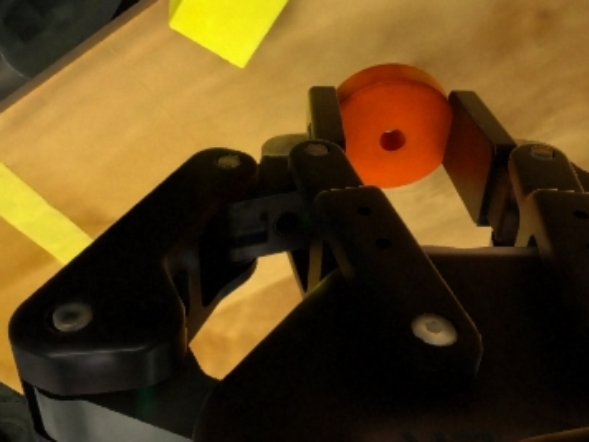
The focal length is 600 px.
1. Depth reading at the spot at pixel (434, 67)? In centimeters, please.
23.5 centimeters.
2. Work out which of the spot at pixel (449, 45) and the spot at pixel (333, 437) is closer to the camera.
The spot at pixel (333, 437).
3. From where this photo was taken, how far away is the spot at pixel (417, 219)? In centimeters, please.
28.8 centimeters.
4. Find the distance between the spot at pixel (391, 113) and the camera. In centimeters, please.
16.0 centimeters.
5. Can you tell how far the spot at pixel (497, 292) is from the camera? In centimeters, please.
9.2 centimeters.
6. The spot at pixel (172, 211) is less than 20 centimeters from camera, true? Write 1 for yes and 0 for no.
1
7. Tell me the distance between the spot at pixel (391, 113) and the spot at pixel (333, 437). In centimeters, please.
10.7 centimeters.
